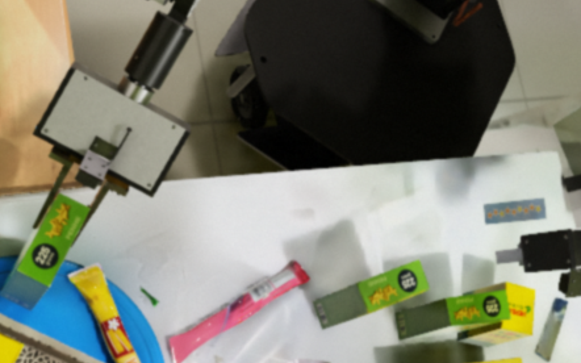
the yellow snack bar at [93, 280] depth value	1.30 meters
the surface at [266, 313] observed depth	1.45 meters
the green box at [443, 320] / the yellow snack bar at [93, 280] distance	0.44 meters
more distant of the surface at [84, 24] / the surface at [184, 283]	the surface at [84, 24]
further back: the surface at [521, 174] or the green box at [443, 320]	the surface at [521, 174]
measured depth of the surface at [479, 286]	1.58 meters
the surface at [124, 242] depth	1.40 meters
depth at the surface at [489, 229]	1.61 meters
